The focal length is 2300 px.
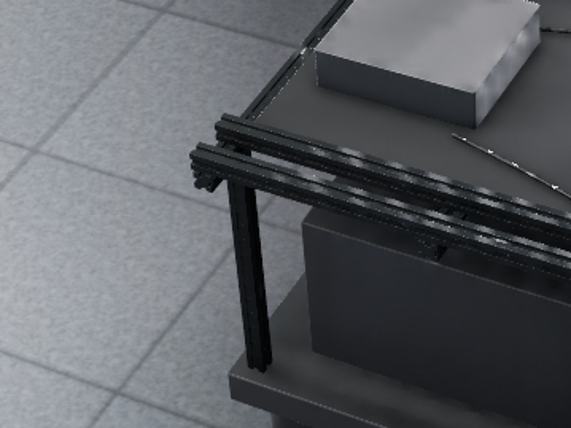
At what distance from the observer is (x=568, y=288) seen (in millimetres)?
3362

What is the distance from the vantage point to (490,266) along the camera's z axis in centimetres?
340.9

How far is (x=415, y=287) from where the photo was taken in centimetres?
347.5

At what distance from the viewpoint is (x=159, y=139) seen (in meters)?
4.526

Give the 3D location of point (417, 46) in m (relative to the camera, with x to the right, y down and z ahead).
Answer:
(0.193, -0.244, 3.369)

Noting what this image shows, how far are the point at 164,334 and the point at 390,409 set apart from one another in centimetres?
65.1

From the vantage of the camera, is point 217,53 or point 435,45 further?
point 217,53

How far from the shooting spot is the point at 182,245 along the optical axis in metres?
4.286

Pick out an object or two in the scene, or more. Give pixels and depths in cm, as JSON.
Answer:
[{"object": "grey box", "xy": [444, 51], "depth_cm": 335.6}]

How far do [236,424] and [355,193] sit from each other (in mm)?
846

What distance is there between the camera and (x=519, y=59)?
3409 millimetres

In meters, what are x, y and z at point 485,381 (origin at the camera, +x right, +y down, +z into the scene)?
(0.307, 0.256, 3.531)

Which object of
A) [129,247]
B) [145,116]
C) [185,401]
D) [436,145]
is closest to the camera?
[436,145]

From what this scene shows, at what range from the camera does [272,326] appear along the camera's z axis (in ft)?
12.293

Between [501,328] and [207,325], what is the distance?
0.825m

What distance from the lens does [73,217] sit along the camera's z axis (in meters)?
4.369

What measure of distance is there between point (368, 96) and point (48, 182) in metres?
1.218
